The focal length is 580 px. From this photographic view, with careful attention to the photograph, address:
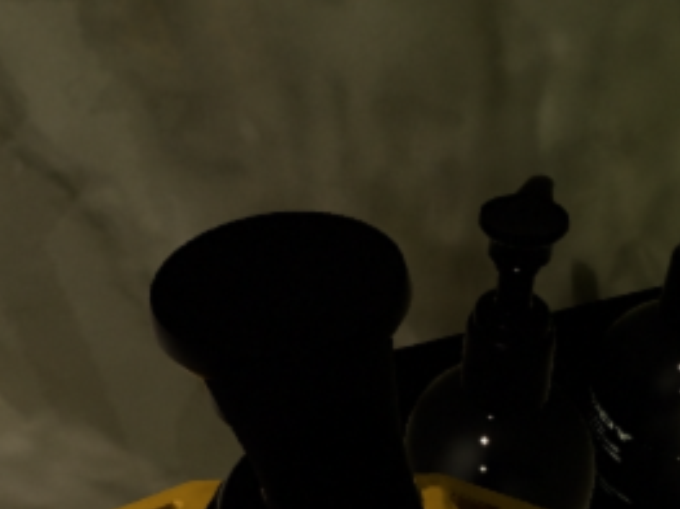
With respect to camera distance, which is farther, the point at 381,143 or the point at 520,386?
the point at 381,143

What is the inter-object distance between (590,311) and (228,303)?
24.7 centimetres

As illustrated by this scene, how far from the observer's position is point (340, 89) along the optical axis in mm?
185

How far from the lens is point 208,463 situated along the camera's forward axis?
0.260 metres

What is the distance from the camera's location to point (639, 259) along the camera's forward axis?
0.856 feet

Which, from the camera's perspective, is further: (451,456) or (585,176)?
(585,176)

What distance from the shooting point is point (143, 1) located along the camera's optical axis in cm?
15.8

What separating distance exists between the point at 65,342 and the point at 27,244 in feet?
0.137

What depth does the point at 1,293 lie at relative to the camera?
193 mm

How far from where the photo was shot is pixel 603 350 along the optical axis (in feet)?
0.791

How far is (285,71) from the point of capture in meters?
0.178

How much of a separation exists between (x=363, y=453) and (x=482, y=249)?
207mm

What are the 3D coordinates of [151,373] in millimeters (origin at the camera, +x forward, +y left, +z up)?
(226, 74, -46)

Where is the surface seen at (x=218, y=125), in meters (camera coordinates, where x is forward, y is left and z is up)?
(0.182, 0.038, 0.041)

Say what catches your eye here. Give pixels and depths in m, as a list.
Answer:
- body wash bottle (668, 437): 0.216 m

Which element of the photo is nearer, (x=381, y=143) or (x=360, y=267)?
(x=360, y=267)

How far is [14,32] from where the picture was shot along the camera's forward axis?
0.155m
